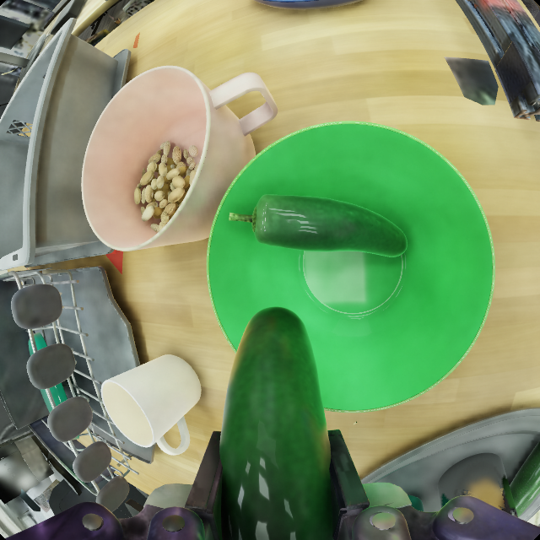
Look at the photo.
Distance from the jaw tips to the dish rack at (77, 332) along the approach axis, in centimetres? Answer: Along the gripper's pointing direction, the dish rack at (77, 332) lies ahead of the fingertips by 16.2 cm.
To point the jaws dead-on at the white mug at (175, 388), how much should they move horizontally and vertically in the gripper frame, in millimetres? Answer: Aligning the claw with the white mug at (175, 388) in the tool frame takes 88 mm to the left and 45 mm down.
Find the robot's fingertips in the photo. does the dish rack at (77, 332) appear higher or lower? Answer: In the photo, the dish rack at (77, 332) appears higher than the robot's fingertips.
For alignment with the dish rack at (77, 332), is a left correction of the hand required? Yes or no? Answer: Yes
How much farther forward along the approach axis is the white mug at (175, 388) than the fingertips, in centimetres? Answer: The forward distance from the fingertips along the tool axis to the white mug at (175, 388) is 13.0 cm.
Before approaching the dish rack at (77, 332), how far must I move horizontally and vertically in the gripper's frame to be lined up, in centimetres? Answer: To center the dish rack at (77, 332) on the tool axis, the gripper moves 22.8 cm to the left and 1.2 cm down.
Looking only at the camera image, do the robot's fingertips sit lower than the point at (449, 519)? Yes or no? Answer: No.
